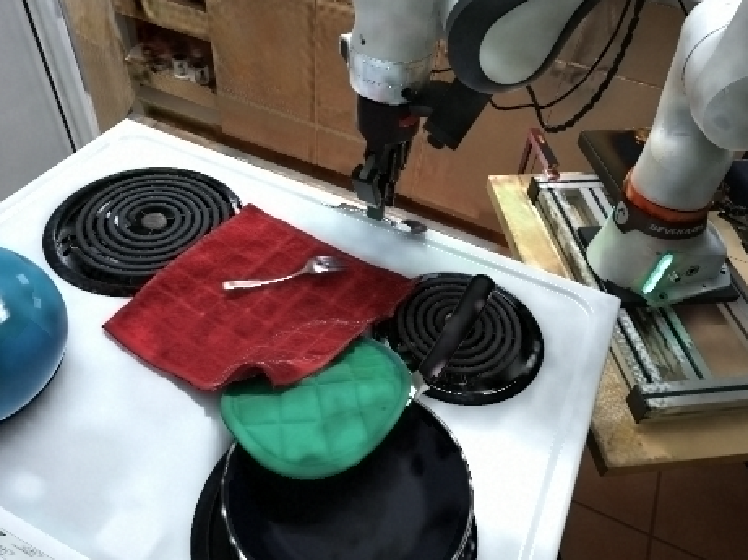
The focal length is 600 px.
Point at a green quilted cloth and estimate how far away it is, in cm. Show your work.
Location: (265, 416)
Opposite edges: (240, 444), (410, 382)
Apparent span = √((410 − 240)² + (444 − 382)²) = 181 px
Physical span ≈ 16.4 cm
Depth = focal length × physical span / apparent span = 600 × 16.4 / 181 = 54.4 cm
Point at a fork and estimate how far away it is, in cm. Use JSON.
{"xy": [312, 265], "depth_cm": 70.9}
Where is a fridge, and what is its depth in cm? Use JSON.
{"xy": [60, 26], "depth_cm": 100.1}
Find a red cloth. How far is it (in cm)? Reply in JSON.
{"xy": [190, 310], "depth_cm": 66.5}
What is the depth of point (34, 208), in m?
0.765
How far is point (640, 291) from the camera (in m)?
0.909
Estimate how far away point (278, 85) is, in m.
2.048
